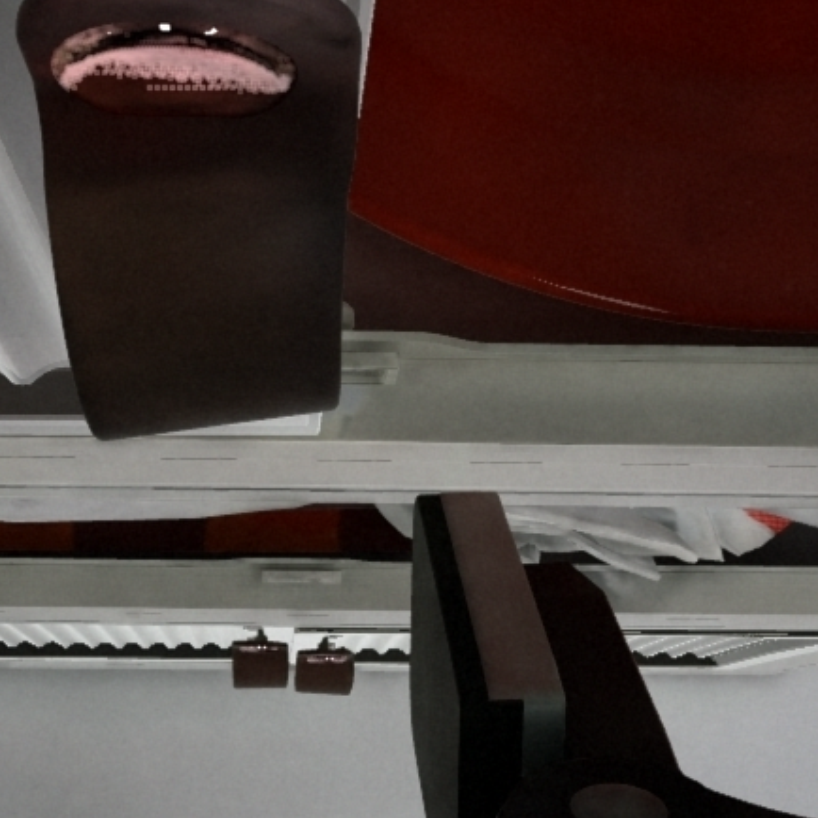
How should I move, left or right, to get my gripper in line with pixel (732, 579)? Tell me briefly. Right, I think.
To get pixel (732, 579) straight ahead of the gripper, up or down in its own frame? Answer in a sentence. Shift down.
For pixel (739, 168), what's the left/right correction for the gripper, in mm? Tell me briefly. From here, 81 millimeters right.
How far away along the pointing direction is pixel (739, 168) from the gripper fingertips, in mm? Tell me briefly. About 138 millimeters, forward only.
